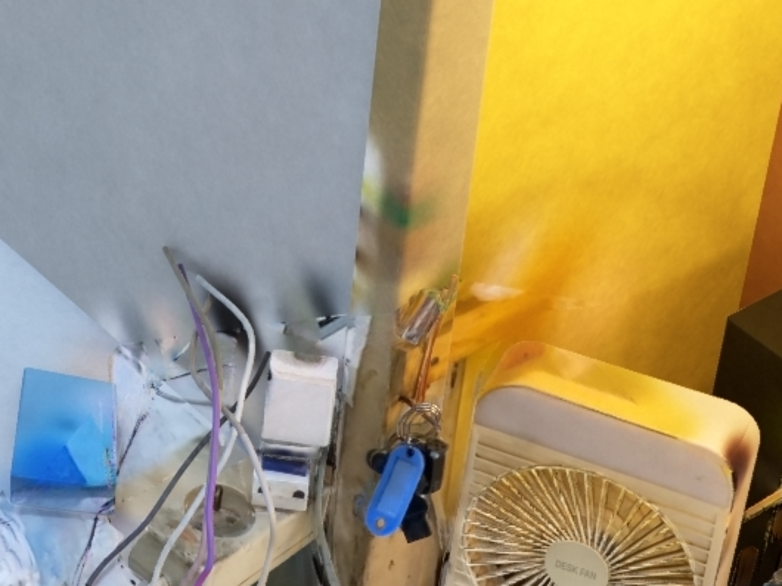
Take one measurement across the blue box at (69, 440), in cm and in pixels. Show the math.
Real size ≈ 5.9 cm
Edges: (16, 434), (116, 447)
Size in the image = √((116 − 16)² + (447 − 434)²) = 101 px
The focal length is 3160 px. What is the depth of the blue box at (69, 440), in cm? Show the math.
Depth = focal length × real size ÷ size in the image = 3160 × 5.9 ÷ 101 = 184.6 cm
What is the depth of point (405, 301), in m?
1.659
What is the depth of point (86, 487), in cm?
180.2
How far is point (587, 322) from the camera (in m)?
1.807
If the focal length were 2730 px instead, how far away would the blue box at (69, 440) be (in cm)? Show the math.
Depth = focal length × real size ÷ size in the image = 2730 × 5.9 ÷ 101 = 159.5 cm
